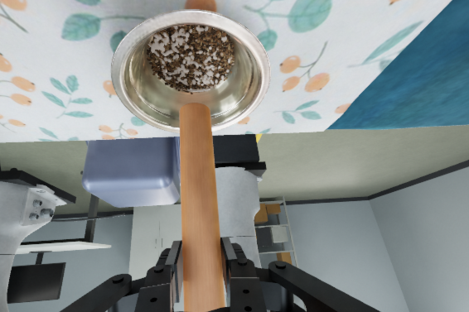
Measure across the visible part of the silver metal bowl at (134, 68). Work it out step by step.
Real size ≈ 12.6 cm
Opposite edges: (111, 71), (270, 71)
Apparent size = 270 - 111 = 159 px
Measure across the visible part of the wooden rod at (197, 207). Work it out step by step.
Real size ≈ 2.6 cm
Opposite edges: (181, 208), (217, 206)
Apparent size = sqrt((217 - 181)^2 + (208 - 206)^2) = 36 px
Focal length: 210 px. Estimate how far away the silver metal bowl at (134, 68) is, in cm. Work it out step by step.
Distance from the camera = focal length * real size / apparent size = 210 * 12.6 / 159 = 16.6 cm
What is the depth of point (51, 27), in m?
0.17
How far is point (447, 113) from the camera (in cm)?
33.1
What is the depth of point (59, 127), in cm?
29.0
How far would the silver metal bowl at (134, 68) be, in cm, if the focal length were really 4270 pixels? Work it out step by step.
Distance from the camera = focal length * real size / apparent size = 4270 * 12.6 / 159 = 338.4 cm
